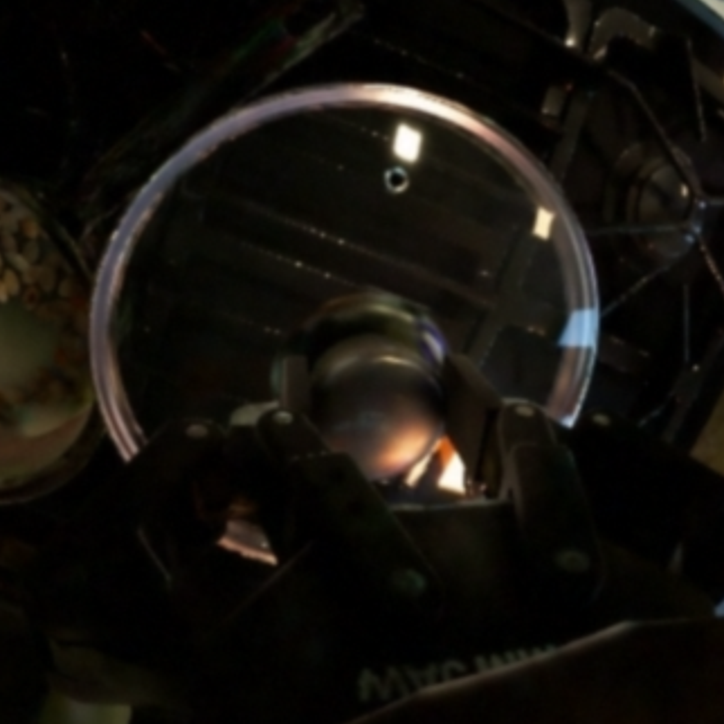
### Who's farther from the camera here, point (630, 455) or point (628, 95)?
From the camera's viewpoint, the farther of point (630, 455) and point (628, 95) is point (628, 95).

### How far off is point (19, 675) from point (700, 489)? Roughly is fine.
As the crow flies, point (700, 489) to point (19, 675) is 38 centimeters.

### Camera-to-point (3, 61) range? Roughly is fine.
In this image, the depth of point (3, 61) is roughly 29 centimeters.

### How much is the distance from point (3, 61) to point (630, 455)? Roughly is fine.
The direct distance between point (3, 61) and point (630, 455) works out to 41 centimeters.

### How distant is point (531, 475) from point (632, 428)? Roughly is fine.
As the crow flies, point (632, 428) to point (531, 475) is 4 centimeters.

